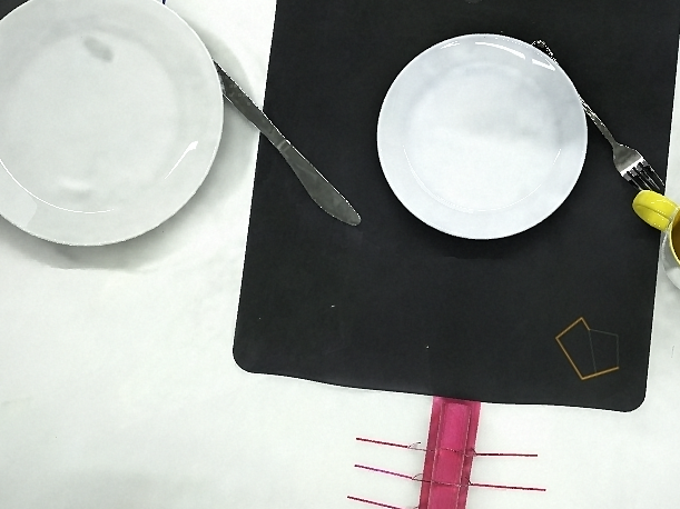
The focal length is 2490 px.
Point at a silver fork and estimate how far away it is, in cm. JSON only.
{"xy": [624, 158], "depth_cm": 225.1}
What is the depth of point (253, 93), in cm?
227.5
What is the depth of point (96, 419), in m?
2.227
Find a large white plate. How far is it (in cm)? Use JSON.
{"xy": [124, 162], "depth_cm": 225.5}
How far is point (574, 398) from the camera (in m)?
2.218
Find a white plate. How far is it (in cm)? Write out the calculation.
Location: (483, 107)
Edges: (377, 136), (587, 136)
Size in pixels = 587 - 377 = 210 px
Real size ~ 18.9 cm
Distance from the camera = focal length * real size / size in pixels = 2490 * 18.9 / 210 = 224.1 cm
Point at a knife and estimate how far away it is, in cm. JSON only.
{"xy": [301, 165], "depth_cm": 225.7}
